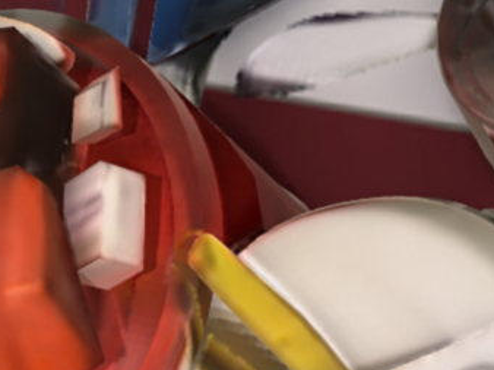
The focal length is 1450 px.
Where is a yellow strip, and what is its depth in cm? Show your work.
Pixel: (320, 366)
Opposite edges: (254, 333), (286, 301)
Size in pixels = √((286 − 254)² + (333 − 301)²) = 45 px
Real size ≈ 2.0 cm
Depth = focal length × real size / size in pixels = 1450 × 2.0 / 45 = 64.4 cm
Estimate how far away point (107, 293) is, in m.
0.707
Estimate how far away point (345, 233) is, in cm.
65.4
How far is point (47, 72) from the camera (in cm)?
67.7
